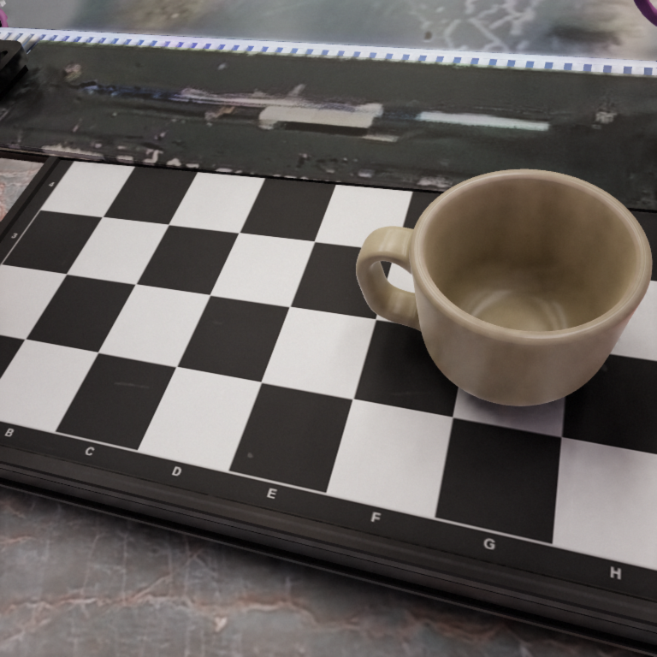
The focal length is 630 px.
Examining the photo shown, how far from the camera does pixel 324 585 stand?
226mm

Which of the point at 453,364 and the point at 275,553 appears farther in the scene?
the point at 275,553

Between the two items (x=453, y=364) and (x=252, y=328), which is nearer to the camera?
(x=453, y=364)

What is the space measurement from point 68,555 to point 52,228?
149 millimetres

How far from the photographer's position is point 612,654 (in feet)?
0.663

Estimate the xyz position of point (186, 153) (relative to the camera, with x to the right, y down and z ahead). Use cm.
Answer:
(-8.5, -10.4, 37.3)

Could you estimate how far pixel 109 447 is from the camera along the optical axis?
0.743 ft

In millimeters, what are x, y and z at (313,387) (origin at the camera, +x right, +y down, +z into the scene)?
(-5, 21, 229)

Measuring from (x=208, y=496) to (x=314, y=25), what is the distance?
1.149 ft

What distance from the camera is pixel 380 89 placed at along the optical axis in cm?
38.2

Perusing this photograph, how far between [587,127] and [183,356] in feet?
0.813

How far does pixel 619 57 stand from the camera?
0.369 meters

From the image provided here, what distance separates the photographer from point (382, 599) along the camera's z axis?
0.725 ft

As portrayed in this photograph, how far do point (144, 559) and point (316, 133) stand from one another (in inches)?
9.73

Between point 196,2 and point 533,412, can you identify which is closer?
point 533,412

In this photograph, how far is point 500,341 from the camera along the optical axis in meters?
0.167

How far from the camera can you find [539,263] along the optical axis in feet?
0.729
